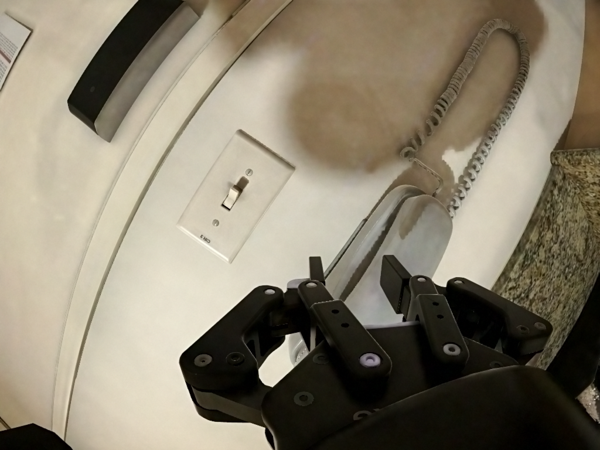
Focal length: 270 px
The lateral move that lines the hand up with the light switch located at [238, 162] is 92 mm left.
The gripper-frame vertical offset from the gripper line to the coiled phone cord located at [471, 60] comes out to 199 mm up.
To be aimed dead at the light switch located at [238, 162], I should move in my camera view up.
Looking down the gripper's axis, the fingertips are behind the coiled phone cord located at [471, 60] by 124 mm.
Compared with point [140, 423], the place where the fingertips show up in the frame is higher.
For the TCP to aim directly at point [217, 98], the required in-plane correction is 116 mm left and 131 mm up.
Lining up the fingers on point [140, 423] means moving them 284 mm left and 311 mm down.
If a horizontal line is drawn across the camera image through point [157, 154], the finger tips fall below it.
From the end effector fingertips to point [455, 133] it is 219 mm.
